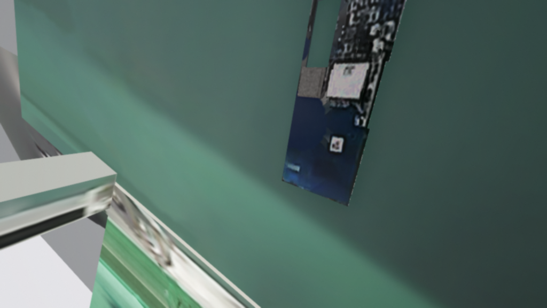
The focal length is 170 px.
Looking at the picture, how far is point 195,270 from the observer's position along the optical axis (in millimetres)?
139

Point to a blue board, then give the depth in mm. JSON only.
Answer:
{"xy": [334, 108], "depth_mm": 79}

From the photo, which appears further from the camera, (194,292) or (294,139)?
(194,292)

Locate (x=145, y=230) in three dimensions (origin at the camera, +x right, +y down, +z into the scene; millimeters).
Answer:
(-113, 67, 152)

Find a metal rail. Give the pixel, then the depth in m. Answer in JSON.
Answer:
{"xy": [141, 231], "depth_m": 0.154}

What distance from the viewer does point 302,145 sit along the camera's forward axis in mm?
90

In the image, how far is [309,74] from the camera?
0.08 meters

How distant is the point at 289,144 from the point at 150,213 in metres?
0.14

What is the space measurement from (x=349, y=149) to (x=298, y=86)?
0.132ft

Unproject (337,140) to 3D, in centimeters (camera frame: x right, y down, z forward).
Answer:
(3.0, -0.6, 8.0)

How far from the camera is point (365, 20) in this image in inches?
2.69

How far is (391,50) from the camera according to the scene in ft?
0.21

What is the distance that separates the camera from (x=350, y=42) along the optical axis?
0.07 m

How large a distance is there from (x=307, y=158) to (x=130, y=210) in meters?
0.17

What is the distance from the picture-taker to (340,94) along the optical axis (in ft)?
0.25

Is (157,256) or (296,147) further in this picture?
(157,256)

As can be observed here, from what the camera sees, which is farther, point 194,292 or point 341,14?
point 194,292

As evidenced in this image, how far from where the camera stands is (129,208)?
0.505 feet
